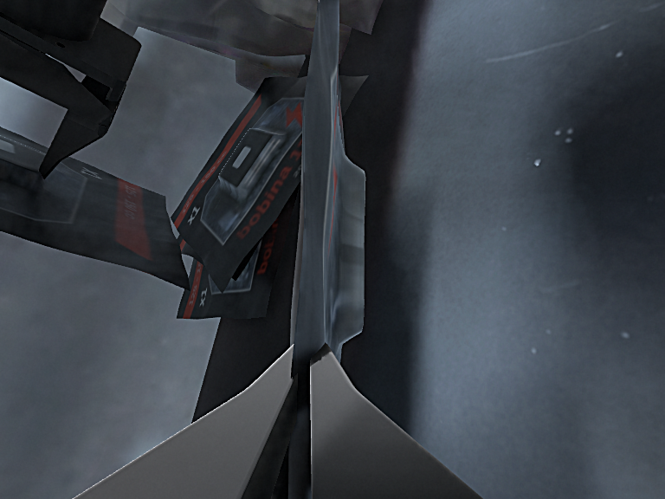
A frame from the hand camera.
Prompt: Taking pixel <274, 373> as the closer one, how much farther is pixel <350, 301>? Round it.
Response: 7 centimeters

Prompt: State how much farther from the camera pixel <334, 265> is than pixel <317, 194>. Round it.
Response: 4 centimeters

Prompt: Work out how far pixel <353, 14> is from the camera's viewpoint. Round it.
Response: 39 centimeters

